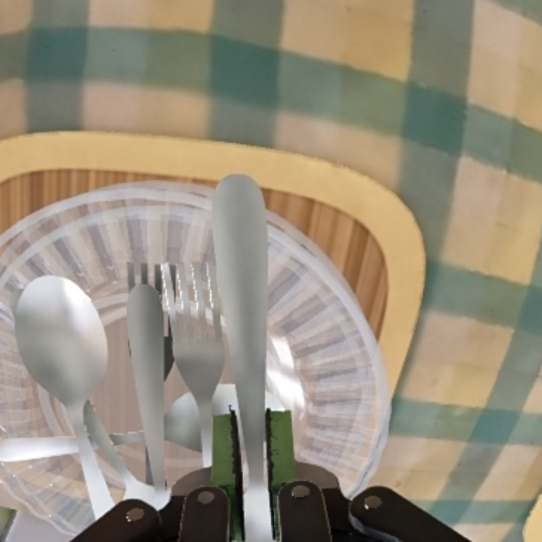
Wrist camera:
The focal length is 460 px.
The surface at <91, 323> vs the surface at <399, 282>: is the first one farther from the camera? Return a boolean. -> False
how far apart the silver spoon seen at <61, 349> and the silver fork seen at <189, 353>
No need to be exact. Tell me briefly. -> ~5cm
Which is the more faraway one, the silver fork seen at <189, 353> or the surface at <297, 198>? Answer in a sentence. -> The surface at <297, 198> is more distant.
